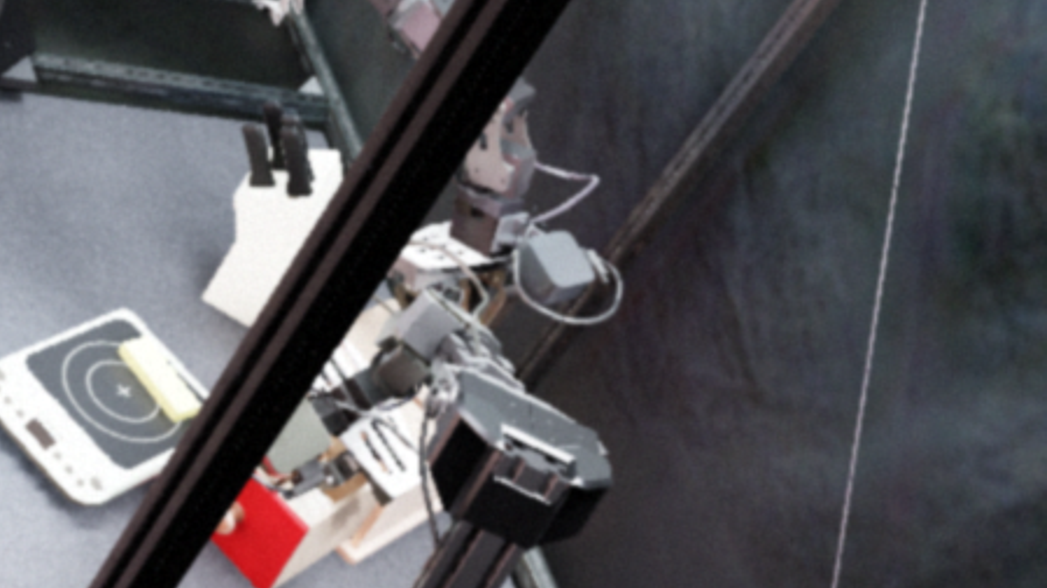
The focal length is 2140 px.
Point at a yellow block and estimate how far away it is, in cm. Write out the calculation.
Location: (169, 390)
Opposite edges: (129, 340), (190, 417)
Apparent size = √((190 − 129)² + (417 − 340)²) = 98 px
Physical size ≈ 8.1 cm
Distance from the camera = focal length × physical size / apparent size = 2140 × 8.1 / 98 = 176.9 cm
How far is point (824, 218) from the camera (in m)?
1.58
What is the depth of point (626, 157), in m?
1.78
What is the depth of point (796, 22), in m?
1.56
